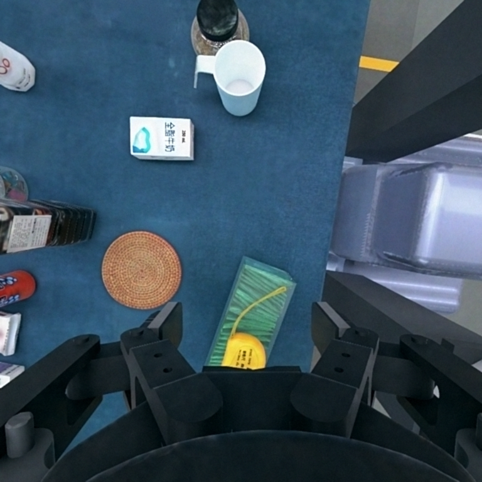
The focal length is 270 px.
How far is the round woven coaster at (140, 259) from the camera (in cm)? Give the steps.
Actual size ≈ 15.8 cm
Edges: (101, 270), (181, 270)
Apparent size = 181 - 101 = 80 px
Depth = focal length * actual size / apparent size = 270 * 15.8 / 80 = 53.3 cm
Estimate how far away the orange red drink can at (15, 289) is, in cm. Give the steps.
Actual size ≈ 5.6 cm
Edges: (10, 272), (19, 300)
Apparent size = sqrt((19 - 10)^2 + (300 - 272)^2) = 29 px
Depth = focal length * actual size / apparent size = 270 * 5.6 / 29 = 52.1 cm
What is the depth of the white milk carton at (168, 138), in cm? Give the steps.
Actual size ≈ 10.8 cm
Edges: (130, 137), (193, 139)
Apparent size = sqrt((193 - 130)^2 + (139 - 137)^2) = 63 px
Depth = focal length * actual size / apparent size = 270 * 10.8 / 63 = 46.3 cm
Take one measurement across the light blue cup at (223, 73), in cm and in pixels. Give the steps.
Actual size ≈ 10.3 cm
Edges: (195, 66), (262, 83)
Apparent size = sqrt((262 - 195)^2 + (83 - 66)^2) = 69 px
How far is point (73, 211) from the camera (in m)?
0.453
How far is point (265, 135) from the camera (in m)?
0.512
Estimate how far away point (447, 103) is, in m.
0.432
